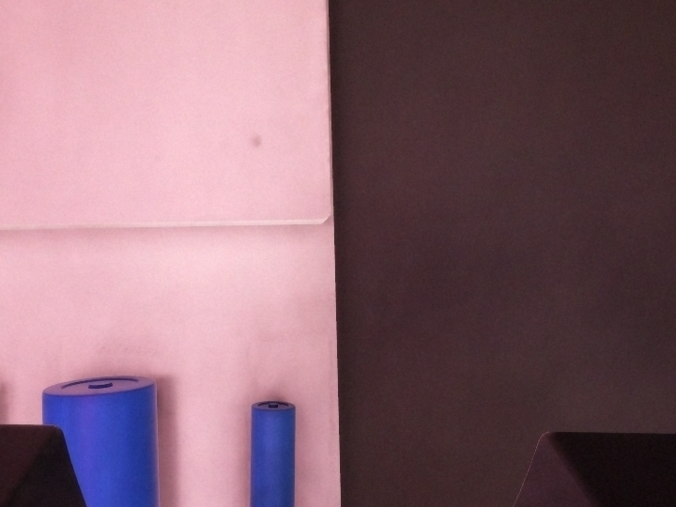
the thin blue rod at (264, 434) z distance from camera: 18.0 cm
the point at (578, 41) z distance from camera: 21.8 cm
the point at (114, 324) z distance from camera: 18.9 cm
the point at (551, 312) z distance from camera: 21.2 cm
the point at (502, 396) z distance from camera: 20.9 cm
